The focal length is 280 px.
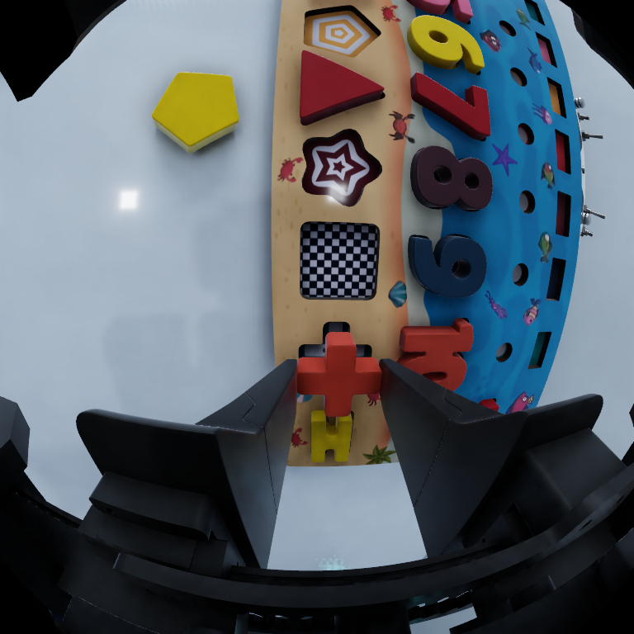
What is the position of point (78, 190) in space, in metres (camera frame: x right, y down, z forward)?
(-0.100, -0.053, 0.080)

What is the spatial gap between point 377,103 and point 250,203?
7.1cm

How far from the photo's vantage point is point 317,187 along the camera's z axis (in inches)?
4.34

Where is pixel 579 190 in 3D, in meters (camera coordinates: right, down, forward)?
(0.155, -0.075, 0.101)

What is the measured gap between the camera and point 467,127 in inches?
3.59

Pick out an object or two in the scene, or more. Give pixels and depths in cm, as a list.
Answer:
- red number [475, 125]: 8.9 cm
- red cross block [342, 363]: 10.1 cm
- dark blue number [432, 262]: 10.9 cm
- purple number [425, 168]: 9.6 cm
- yellow pentagon block [207, 100]: 8.0 cm

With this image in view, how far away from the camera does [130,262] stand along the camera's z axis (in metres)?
0.100

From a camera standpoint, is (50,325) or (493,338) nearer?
(50,325)

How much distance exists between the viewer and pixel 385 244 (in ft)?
0.373

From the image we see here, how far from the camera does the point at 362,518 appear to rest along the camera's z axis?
241mm

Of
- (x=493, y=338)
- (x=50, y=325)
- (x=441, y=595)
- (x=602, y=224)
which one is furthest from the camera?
(x=602, y=224)

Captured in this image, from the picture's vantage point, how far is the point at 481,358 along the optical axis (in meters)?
0.133

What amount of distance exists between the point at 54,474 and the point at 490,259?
28.4 centimetres

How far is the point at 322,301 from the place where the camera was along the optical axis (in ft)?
0.398

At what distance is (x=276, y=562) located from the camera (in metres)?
0.218

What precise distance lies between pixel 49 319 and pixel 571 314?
1.723ft

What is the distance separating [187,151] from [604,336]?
1.546ft

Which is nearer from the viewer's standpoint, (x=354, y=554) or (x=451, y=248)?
(x=451, y=248)
